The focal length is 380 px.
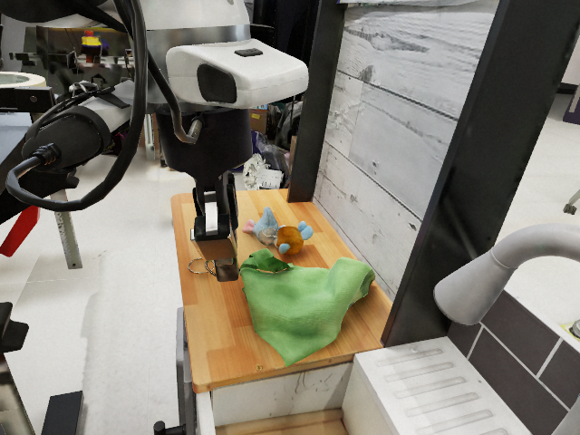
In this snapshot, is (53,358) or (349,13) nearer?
(349,13)

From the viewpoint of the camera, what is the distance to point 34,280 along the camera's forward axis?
1.256 metres

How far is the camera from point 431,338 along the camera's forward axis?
419 millimetres

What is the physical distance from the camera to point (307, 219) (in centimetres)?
63.1

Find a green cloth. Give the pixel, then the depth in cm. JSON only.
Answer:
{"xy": [312, 320], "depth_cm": 38.0}

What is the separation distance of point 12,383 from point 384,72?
479 mm

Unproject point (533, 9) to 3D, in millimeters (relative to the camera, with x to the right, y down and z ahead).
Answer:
(169, -144, 261)

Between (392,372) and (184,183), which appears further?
(184,183)

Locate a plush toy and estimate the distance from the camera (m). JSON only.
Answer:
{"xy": [270, 228], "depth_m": 0.537}

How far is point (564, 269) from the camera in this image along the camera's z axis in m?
1.679

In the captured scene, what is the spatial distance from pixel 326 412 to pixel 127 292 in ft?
3.329

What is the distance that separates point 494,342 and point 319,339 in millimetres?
169

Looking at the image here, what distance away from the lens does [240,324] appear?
408 millimetres

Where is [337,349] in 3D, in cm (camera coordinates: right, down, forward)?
(5.0, 13.8, 39.3)

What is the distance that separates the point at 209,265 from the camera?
49.5 cm

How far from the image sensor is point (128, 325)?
3.707 feet

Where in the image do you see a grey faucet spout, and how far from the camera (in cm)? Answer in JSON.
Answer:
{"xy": [468, 294], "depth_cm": 25.5}

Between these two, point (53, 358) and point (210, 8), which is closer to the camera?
point (210, 8)

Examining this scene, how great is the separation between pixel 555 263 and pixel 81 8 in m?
2.032

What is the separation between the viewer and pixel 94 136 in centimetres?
23.3
